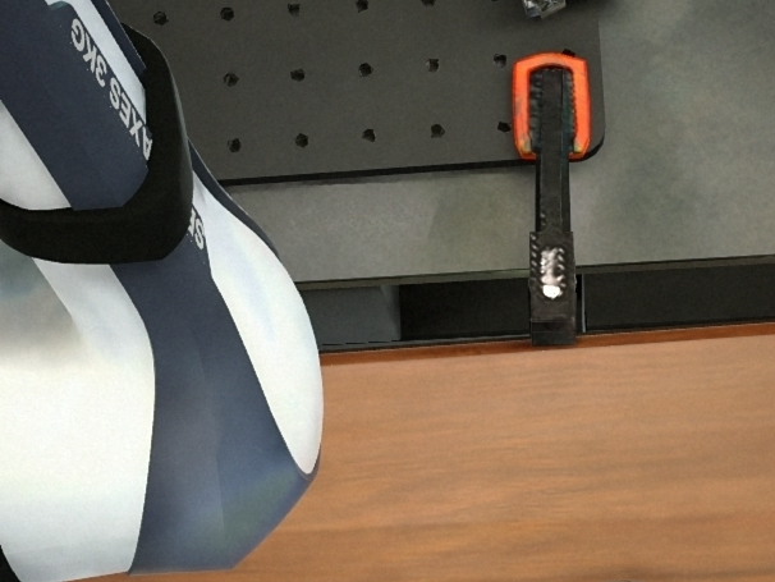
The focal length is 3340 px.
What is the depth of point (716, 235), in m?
1.25
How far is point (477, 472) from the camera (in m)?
1.22
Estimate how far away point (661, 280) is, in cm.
193.0
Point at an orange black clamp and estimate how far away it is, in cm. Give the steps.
Pixel: (545, 88)
Opposite edges: (551, 53), (551, 346)
Span in pixels = 346 − 53 = 293 px
Actual span ≈ 11.0 cm
Distance = focal length × actual span / span in pixels = 3340 × 11.0 / 293 = 125.4 cm
